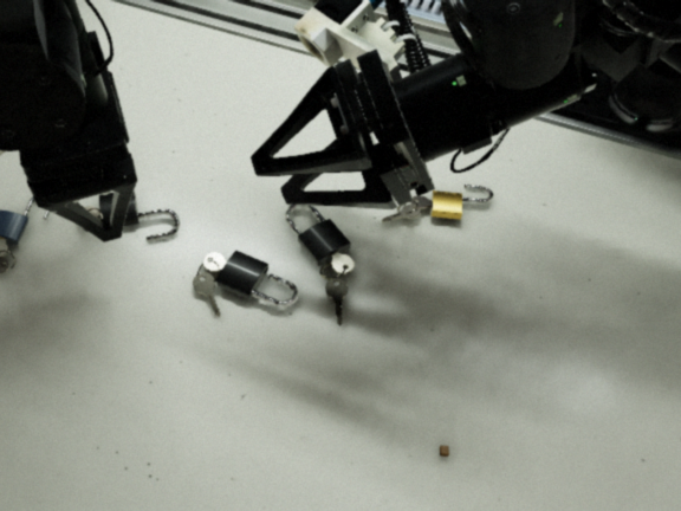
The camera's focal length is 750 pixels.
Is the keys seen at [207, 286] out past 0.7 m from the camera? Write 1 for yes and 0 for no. 0
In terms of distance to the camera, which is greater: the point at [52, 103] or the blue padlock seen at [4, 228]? blue padlock seen at [4, 228]
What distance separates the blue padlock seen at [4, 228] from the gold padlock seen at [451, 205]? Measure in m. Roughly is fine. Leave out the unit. 0.36
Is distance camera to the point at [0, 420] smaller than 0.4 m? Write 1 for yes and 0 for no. 0
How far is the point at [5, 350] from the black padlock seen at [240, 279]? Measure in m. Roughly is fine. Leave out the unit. 0.18
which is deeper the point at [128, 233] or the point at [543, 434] point at [128, 233]
